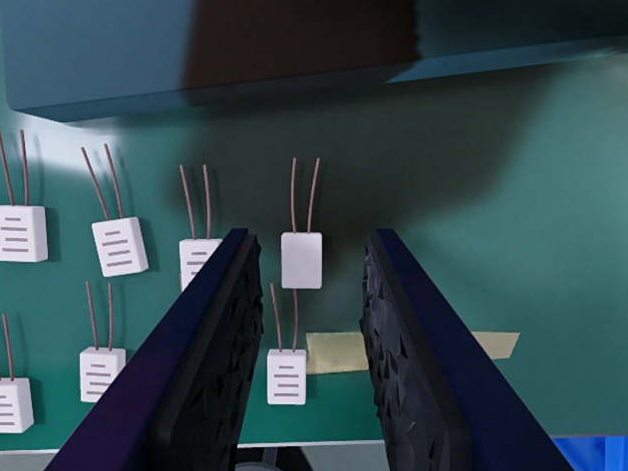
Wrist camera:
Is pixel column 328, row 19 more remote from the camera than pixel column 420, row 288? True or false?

True.

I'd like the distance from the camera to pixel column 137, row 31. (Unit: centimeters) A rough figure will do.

8 centimetres.

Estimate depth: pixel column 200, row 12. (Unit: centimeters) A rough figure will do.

8 centimetres.

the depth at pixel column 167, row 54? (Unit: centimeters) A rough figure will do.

8 centimetres.

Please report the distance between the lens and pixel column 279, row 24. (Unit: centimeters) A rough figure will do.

8 centimetres.

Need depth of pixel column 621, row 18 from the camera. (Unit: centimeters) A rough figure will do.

8 centimetres.

